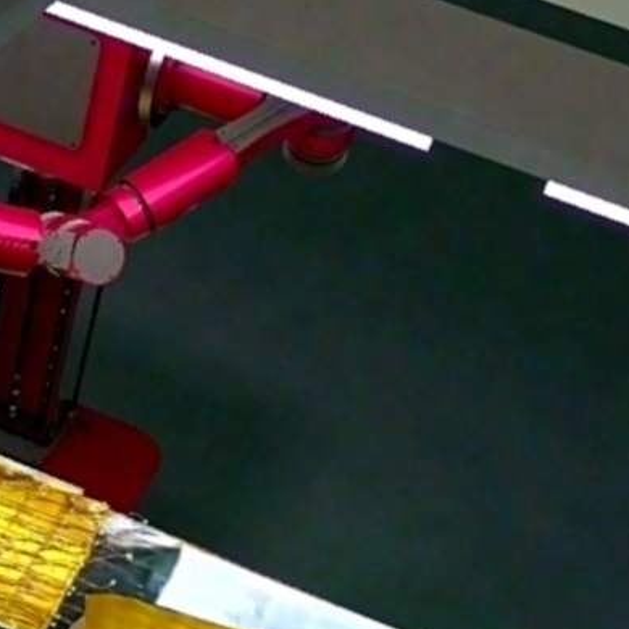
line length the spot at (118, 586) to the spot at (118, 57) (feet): 2.2
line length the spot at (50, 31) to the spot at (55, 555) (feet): 2.2
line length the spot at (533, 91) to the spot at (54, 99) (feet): 2.6
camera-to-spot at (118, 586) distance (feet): 5.8
